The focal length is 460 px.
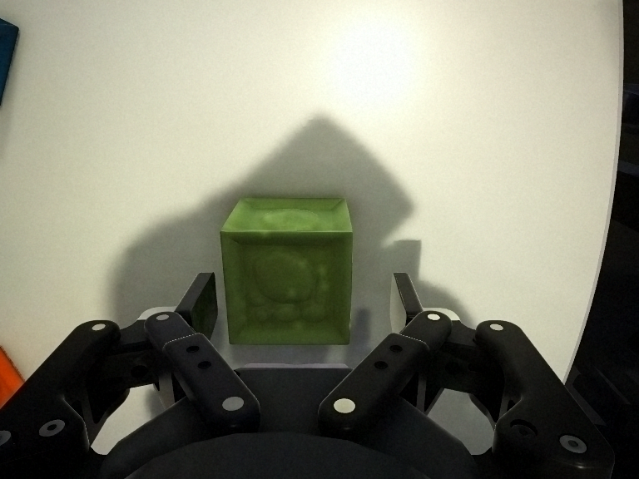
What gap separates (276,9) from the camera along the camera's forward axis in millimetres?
205

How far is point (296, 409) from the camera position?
11.3cm

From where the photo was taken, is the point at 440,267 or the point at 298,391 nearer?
the point at 298,391

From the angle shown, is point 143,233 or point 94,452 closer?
point 94,452

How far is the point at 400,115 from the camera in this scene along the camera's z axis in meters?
0.221

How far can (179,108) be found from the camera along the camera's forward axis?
0.721ft

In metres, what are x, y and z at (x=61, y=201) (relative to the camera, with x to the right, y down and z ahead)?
(-0.133, -0.019, 0.236)

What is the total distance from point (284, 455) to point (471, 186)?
0.195 metres

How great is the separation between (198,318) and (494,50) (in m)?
0.176

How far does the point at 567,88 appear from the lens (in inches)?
8.54

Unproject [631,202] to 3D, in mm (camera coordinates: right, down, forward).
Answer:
(375, -45, 551)

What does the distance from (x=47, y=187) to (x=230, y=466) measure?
21.8cm

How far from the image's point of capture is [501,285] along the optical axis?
0.828 ft

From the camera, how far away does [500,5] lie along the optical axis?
0.205m

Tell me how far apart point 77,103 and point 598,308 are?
3.940ft

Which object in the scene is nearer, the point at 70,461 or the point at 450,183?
the point at 70,461

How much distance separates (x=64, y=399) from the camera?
11.7 centimetres
